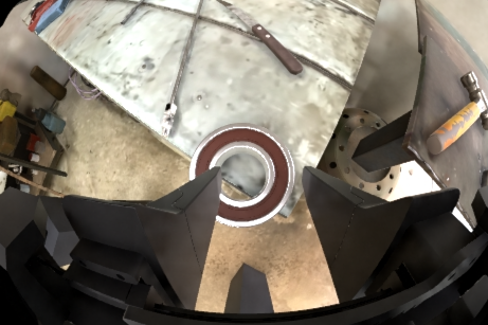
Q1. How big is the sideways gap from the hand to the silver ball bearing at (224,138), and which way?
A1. 3.1 cm left.

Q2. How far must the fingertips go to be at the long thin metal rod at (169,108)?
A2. About 15.7 cm.

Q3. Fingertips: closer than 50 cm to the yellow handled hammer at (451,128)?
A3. Yes.

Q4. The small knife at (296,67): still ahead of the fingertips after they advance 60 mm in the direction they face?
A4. Yes.

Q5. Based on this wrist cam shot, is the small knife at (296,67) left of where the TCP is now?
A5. No.

